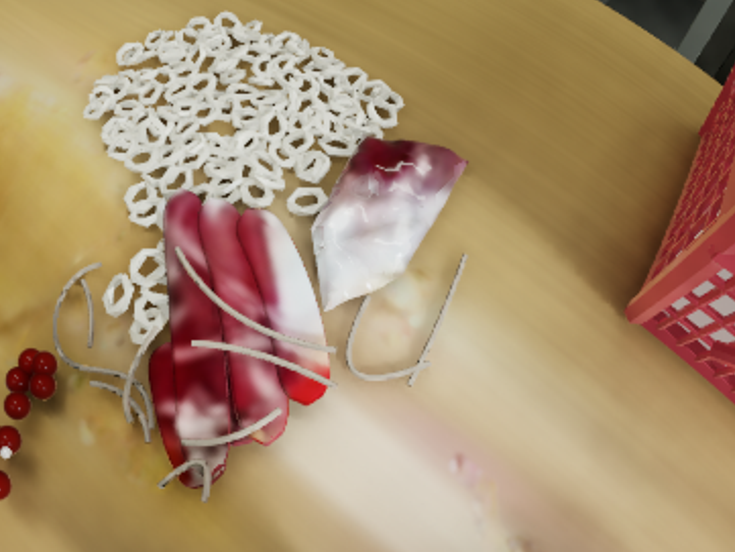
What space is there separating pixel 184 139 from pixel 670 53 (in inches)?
13.96

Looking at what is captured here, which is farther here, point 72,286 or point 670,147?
point 670,147

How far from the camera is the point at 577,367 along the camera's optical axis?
218 mm

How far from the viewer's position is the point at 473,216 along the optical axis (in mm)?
249

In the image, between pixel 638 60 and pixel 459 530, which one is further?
pixel 638 60

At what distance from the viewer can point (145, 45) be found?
281 mm

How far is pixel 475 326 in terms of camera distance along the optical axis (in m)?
0.22

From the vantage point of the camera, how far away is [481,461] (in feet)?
0.64

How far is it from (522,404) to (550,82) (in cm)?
20.2

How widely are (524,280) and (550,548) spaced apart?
4.49 inches

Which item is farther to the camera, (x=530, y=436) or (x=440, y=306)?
(x=440, y=306)

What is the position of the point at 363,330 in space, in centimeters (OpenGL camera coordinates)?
(-0.2, -2.2, -21.5)

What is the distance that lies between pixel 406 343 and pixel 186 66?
18.8cm

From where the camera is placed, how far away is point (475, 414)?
0.667ft

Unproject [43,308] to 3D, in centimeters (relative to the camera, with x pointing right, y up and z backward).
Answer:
(-13.7, -1.2, -20.3)

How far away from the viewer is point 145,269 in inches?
8.54

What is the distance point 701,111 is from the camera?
1.062ft
